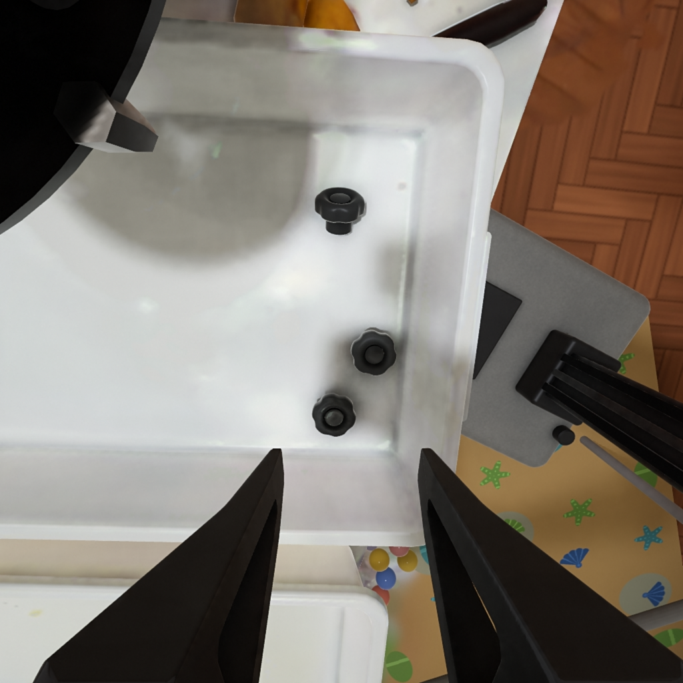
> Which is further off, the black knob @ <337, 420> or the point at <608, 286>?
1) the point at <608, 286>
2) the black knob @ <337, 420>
1) the point at <608, 286>
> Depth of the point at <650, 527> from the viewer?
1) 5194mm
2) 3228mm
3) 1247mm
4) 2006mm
3) 1247mm
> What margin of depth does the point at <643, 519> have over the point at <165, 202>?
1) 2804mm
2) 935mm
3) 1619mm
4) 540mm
2) 935mm
